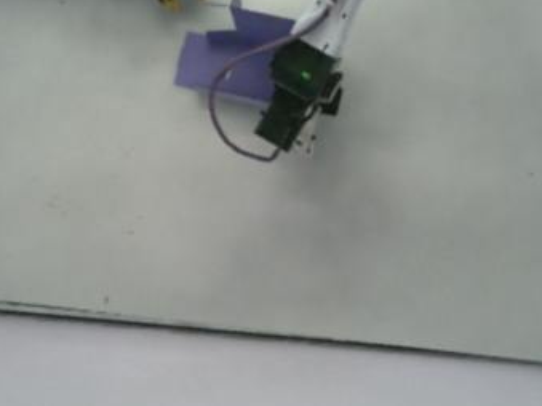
is the surface at column 261, row 50 more distant from the lens than the surface at column 0, row 75
True or false?
=> false
Need depth of the surface at column 515, row 183 from the camera. (Unit: inches) Number only.
=> 40.2
What is the distance between the surface at column 277, row 251 and the surface at column 0, row 75, measured point to point (inches)? Number only.
=> 22.6
Does the surface at column 390, row 200 fall at a range of less than 20 inches from the camera? True or false?
=> false
Roughly how far is the surface at column 261, row 50 from the surface at column 290, row 306 in the actual scene (inches)? Number only.
=> 17.8
Please compute the straight-line distance between the surface at column 261, row 168 and the surface at column 515, row 183. (Unit: inches) Number only.
=> 16.3
what depth is the surface at column 277, row 251 at
(Unit: inches) Number only.
=> 40.4
Estimate the camera's range to the surface at column 261, row 168. (Unit: inches) Number only.
=> 40.9
